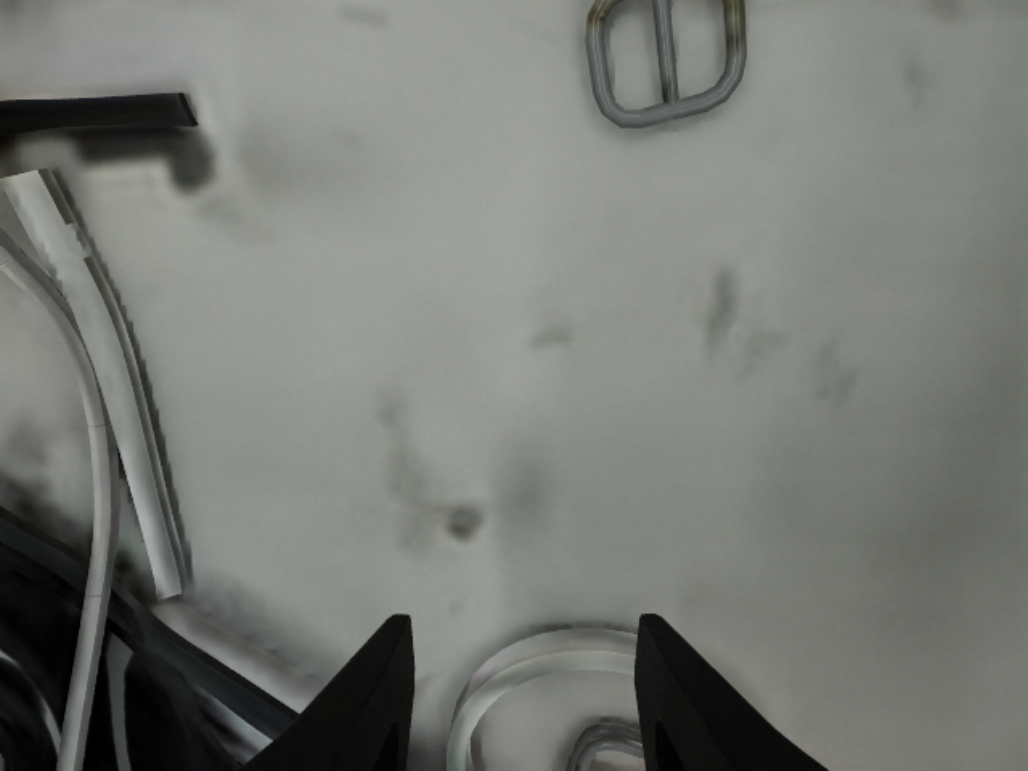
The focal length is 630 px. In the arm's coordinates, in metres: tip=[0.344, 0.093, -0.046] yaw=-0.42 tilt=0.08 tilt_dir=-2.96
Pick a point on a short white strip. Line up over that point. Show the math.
Short white strip: pixel (116, 354)
Spot straight below the gripper: (532, 521)
Gap right in the picture ≈ -0.078 m
Gap up in the picture ≈ 0.037 m
Picture right, in the arm's axes = (cos(yaw), sin(yaw)) = (cos(-0.42), sin(-0.42)) = (0.913, -0.408)
Picture up, in the arm's axes = (-sin(yaw), cos(yaw)) = (0.408, 0.913)
Move = gap right × picture right + gap up × picture up = -0.078 × (0.913, -0.408) + 0.037 × (0.408, 0.913) = (-0.056, 0.066) m
Target = tip + move = (0.344, 0.093) + (-0.056, 0.066) = (0.288, 0.159) m
Length of the move = √((-0.056)² + 0.066²) = 0.087 m
Lined up to begin with (within 0.02 m)? 0.087 ≥ 0.02, so no
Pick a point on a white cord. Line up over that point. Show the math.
White cord: pixel (97, 405)
Spot straight below the gripper: (532, 521)
Gap right in the picture ≈ -0.084 m
Gap up in the picture ≈ 0.026 m
Picture right, in the arm's axes = (cos(yaw), sin(yaw)) = (cos(-0.42), sin(-0.42)) = (0.913, -0.408)
Picture up, in the arm's axes = (-sin(yaw), cos(yaw)) = (0.408, 0.913)
Move = gap right × picture right + gap up × picture up = -0.084 × (0.913, -0.408) + 0.026 × (0.408, 0.913) = (-0.066, 0.058) m
Target = tip + move = (0.344, 0.093) + (-0.066, 0.058) = (0.278, 0.151) m
Length of the move = √((-0.066)² + 0.058²) = 0.088 m
Lined up to begin with (within 0.02 m)? 0.088 ≥ 0.02, so no
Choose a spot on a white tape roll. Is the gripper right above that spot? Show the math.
White tape roll: pixel (493, 681)
Spot straight below the gripper: (532, 521)
Gap right in the picture ≈ -0.008 m
Gap up in the picture ≈ -0.040 m
Picture right, in the arm's axes = (cos(yaw), sin(yaw)) = (cos(-0.42), sin(-0.42)) = (0.913, -0.408)
Picture up, in the arm's axes = (-sin(yaw), cos(yaw)) = (0.408, 0.913)
Move = gap right × picture right + gap up × picture up = -0.008 × (0.913, -0.408) + (-0.040) × (0.408, 0.913) = (-0.024, -0.033) m
Target = tip + move = (0.344, 0.093) + (-0.024, -0.033) = (0.320, 0.060) m
Length of the move = √((-0.024)² + (-0.033)²) = 0.041 m
Lined up (within 0.02 m)? 0.041 ≥ 0.02, so no
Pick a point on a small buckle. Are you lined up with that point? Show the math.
Small buckle: pixel (705, 100)
Spot straight below the gripper: (532, 521)
Gap right in the picture ≈ 0.024 m
Gap up in the picture ≈ 0.080 m
Picture right, in the arm's axes = (cos(yaw), sin(yaw)) = (cos(-0.42), sin(-0.42)) = (0.913, -0.408)
Picture up, in the arm's axes = (-sin(yaw), cos(yaw)) = (0.408, 0.913)
Move = gap right × picture right + gap up × picture up = 0.024 × (0.913, -0.408) + 0.080 × (0.408, 0.913) = (0.055, 0.063) m
Target = tip + move = (0.344, 0.093) + (0.055, 0.063) = (0.399, 0.156) m
Length of the move = √(0.055² + 0.063²) = 0.084 m
Lined up (within 0.02 m)? 0.084 ≥ 0.02, so no
